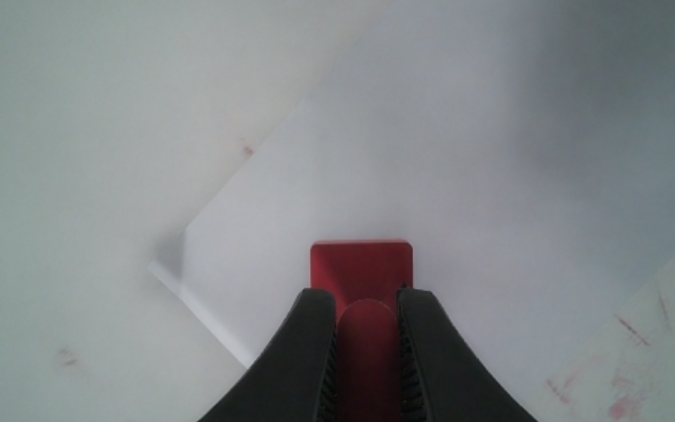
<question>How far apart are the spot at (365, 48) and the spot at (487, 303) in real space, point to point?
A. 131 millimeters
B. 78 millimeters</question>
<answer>B</answer>
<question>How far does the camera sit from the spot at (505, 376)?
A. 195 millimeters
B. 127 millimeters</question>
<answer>A</answer>
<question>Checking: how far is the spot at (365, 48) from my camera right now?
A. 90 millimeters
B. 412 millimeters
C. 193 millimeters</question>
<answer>C</answer>
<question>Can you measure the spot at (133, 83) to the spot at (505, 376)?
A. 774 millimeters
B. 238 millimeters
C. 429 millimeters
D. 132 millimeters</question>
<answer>D</answer>
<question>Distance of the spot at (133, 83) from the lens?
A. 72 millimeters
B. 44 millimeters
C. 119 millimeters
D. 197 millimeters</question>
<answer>D</answer>
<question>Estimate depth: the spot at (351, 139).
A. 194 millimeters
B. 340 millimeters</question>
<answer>A</answer>
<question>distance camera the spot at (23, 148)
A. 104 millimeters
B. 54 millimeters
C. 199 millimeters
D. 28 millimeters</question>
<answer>C</answer>
